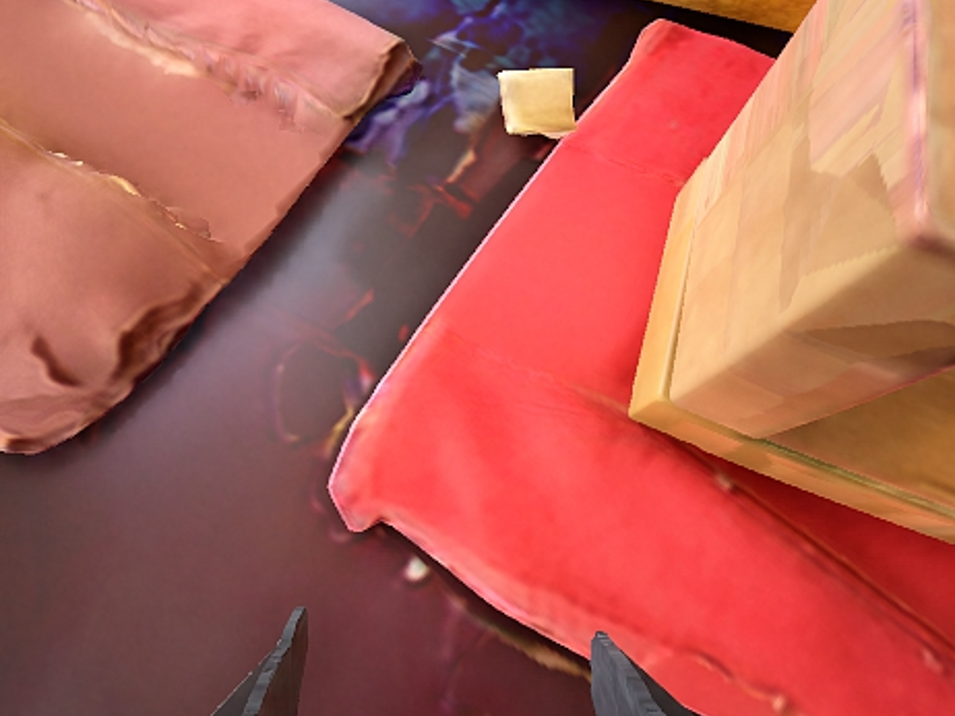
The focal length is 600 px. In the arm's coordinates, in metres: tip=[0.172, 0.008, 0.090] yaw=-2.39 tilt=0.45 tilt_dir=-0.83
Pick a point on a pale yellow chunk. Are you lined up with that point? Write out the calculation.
Pale yellow chunk: pixel (532, 100)
Spot straight below the gripper: (435, 611)
Gap right in the image ≈ 0.027 m
Gap up in the image ≈ 0.121 m
Image right, in the arm's axes = (cos(yaw), sin(yaw)) = (cos(-2.39), sin(-2.39)) = (-0.731, -0.683)
Image up, in the arm's axes = (-sin(yaw), cos(yaw)) = (0.683, -0.731)
Move = gap right × image right + gap up × image up = 0.027 × (-0.731, -0.683) + 0.121 × (0.683, -0.731) = (0.063, -0.107) m
New position = tip + move = (0.172, 0.008) + (0.063, -0.107) = (0.235, -0.099) m
Distance to move = √(0.063² + (-0.107)²) = 0.124 m
Lined up (within 0.02 m)? 0.124 ≥ 0.02, so no
